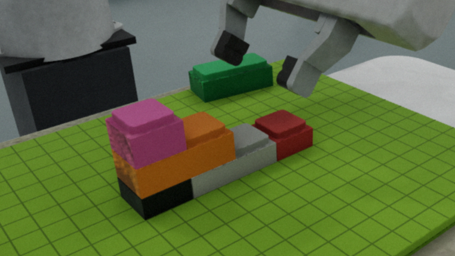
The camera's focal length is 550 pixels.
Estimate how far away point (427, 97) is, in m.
0.571
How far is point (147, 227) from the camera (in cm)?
30.2
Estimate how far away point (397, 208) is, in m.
0.312
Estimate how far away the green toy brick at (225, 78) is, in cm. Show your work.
True size ~ 7.0 cm
Edge pixels: (190, 86), (272, 68)
Size in the image = sqrt((272 - 190)**2 + (86 - 68)**2) = 84 px
Distance from the camera = focal length * true size / size in the image = 550 * 7.0 / 84 = 45.8 cm
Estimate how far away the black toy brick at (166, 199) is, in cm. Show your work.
True size ~ 4.0 cm
Edge pixels: (123, 198), (190, 200)
Size in the image = sqrt((190 - 123)**2 + (200 - 198)**2) = 67 px
Distance from the camera = focal length * true size / size in the image = 550 * 4.0 / 67 = 32.8 cm
